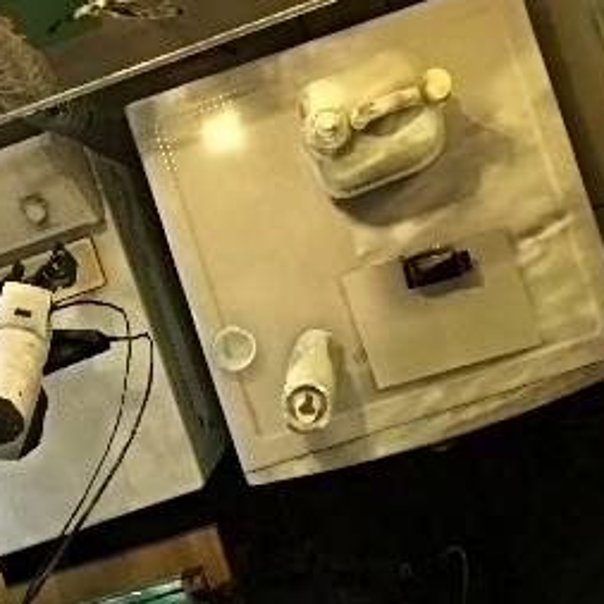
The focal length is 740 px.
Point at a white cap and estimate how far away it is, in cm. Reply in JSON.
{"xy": [242, 347], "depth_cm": 123.0}
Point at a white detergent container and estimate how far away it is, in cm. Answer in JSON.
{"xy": [311, 373], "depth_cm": 106.7}
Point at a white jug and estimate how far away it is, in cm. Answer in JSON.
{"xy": [356, 156], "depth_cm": 103.2}
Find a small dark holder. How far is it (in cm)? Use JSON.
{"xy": [442, 256], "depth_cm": 115.9}
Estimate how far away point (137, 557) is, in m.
1.482
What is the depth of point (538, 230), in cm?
120.6
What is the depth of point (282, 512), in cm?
225.2
